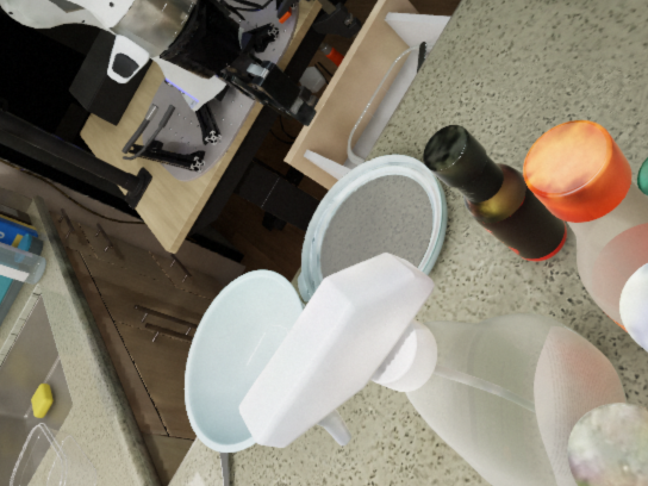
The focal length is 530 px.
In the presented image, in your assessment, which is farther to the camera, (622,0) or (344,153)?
(344,153)

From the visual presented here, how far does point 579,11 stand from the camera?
0.507 m

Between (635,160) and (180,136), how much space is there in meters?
0.925

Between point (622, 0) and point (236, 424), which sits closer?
point (622, 0)

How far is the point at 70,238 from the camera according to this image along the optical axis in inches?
61.73

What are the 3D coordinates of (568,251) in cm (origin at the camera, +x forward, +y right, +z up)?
(42.7, 19.6, -0.7)

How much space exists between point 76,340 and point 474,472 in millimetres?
864

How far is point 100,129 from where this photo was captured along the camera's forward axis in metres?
1.546

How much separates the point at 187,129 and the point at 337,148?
43.3cm

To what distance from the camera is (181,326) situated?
4.621ft

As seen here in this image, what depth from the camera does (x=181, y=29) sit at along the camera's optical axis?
0.489 meters

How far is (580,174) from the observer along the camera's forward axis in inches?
6.96

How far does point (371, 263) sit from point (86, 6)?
41.9 cm

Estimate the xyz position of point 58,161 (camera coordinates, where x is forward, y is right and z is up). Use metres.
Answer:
(1.814, -0.926, 0.285)

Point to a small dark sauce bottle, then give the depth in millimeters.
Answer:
(531,231), 395 millimeters

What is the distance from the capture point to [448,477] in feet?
1.390

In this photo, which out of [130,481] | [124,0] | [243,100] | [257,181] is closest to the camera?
[124,0]

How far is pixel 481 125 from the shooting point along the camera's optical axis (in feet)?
1.756
